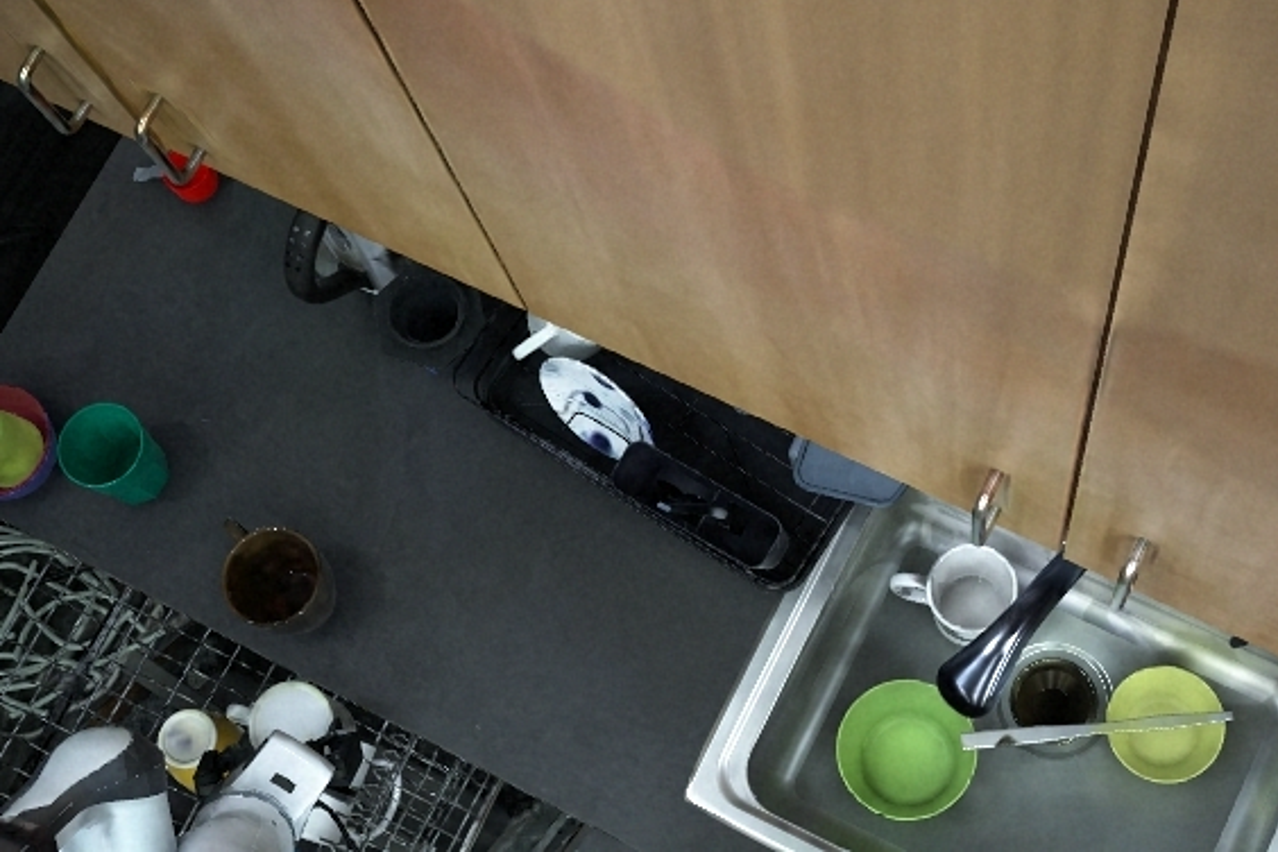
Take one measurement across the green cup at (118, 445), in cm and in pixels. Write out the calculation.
Real size ≈ 8.5 cm
Edges: (101, 491), (131, 412)
Size in the image = √((131 − 101)² + (491 − 412)²) = 85 px
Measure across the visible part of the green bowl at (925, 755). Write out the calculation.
Real size ≈ 13.9 cm
Edges: (854, 700), (955, 801)
Size in the image = √((955 − 854)² + (801 − 700)²) = 143 px
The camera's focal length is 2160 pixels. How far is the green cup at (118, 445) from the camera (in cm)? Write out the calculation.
Distance = focal length × real size / size in the image = 2160 × 8.5 / 85 = 216.0 cm
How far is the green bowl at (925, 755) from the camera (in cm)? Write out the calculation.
Distance = focal length × real size / size in the image = 2160 × 13.9 / 143 = 210.0 cm
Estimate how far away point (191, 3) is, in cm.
137.3
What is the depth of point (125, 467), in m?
2.242
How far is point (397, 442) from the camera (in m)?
2.225
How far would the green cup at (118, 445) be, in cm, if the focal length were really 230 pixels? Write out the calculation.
Distance = focal length × real size / size in the image = 230 × 8.5 / 85 = 23.0 cm
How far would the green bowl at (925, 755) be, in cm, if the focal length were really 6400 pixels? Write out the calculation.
Distance = focal length × real size / size in the image = 6400 × 13.9 / 143 = 622.1 cm
